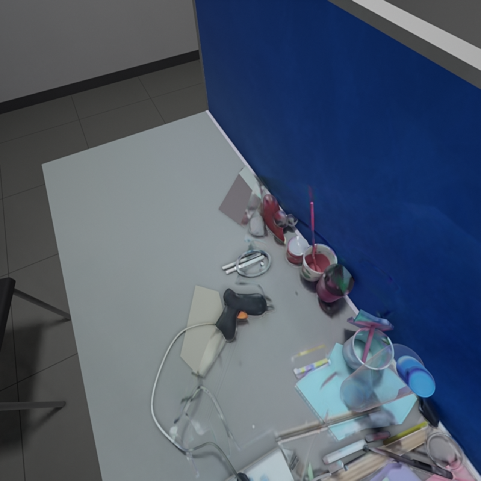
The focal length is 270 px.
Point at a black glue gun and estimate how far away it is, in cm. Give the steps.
Pixel: (231, 309)
Endpoints: (215, 324), (258, 293)
Span in the image = sqrt((258 - 215)^2 + (324 - 293)^2) = 53 px
True span: about 11.7 cm
Distance from the camera = focal length * true span / span in the image = 270 * 11.7 / 53 = 59.6 cm
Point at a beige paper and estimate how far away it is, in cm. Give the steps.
Pixel: (199, 358)
Endpoints: (184, 335), (216, 356)
Span in the image = sqrt((216 - 184)^2 + (356 - 335)^2) = 38 px
True span: about 8.2 cm
Distance from the camera = focal length * true span / span in the image = 270 * 8.2 / 38 = 58.3 cm
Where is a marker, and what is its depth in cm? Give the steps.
Pixel: (348, 450)
Endpoints: (322, 459), (366, 443)
Span in the image = sqrt((366 - 322)^2 + (459 - 443)^2) = 47 px
True span: about 8.3 cm
Distance from the camera = focal length * true span / span in the image = 270 * 8.3 / 47 = 47.7 cm
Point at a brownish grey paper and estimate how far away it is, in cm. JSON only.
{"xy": [233, 204], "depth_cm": 75.9}
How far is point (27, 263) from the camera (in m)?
1.506
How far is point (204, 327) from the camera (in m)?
0.588
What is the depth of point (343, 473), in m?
0.458
